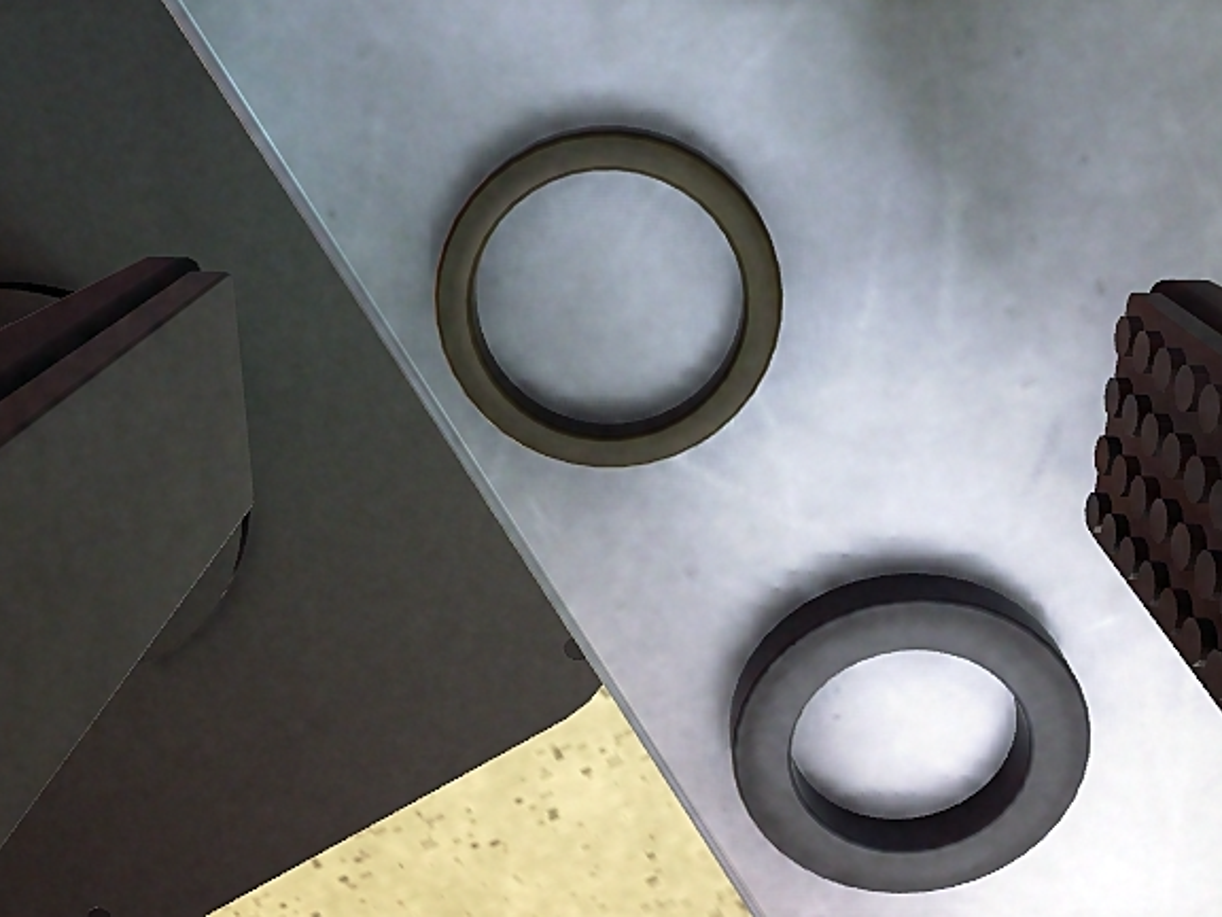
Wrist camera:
- Estimate how far from the lens the thick dark grey ring at (896, 616) is.
1. 0.226 m
2. 0.140 m
- 2. 0.140 m
- How much is the width of the thick dark grey ring at (896, 616)?
1. 0.021 m
2. 0.156 m
3. 0.080 m
4. 0.041 m
- 4. 0.041 m
